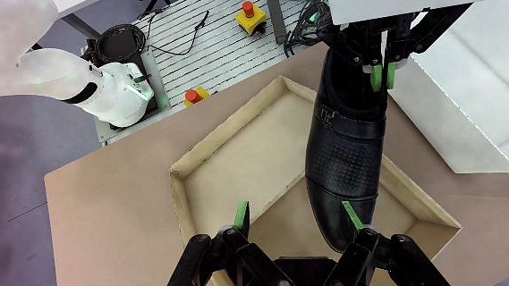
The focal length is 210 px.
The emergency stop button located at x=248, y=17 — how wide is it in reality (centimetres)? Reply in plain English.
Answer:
My estimate is 10.2cm.
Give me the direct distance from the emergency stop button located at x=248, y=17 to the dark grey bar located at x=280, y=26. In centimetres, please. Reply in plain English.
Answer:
Estimated: 10.9cm.
